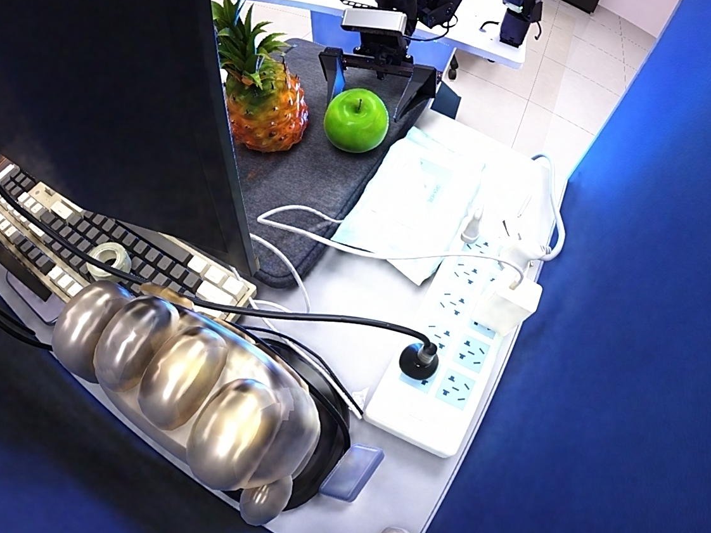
how much deeper in the frame is the charger plug near 508,309 than point 665,210
(Unit: cm) Answer: 15.0 cm.
From where the camera is, is point 137,324 the more distant one compared to point 445,135? (Y/N) Answer: N.
Estimate the true distance between the charger plug near 508,309 and the white charger cable near 474,254. (Unit: cm) Answer: 9.3 cm.
What's the depth to the white charger cable near 474,254 (cm)? Answer: 31.0 cm.
Which object has the greater depth, point 121,388 or point 269,314? Answer: Point 269,314.
Let me know whether point 313,380 is farther from the camera than 20 cm. (Y/N) Answer: Y.
Camera-to-point 203,386 range (cm)? Answer: 13.3 cm.
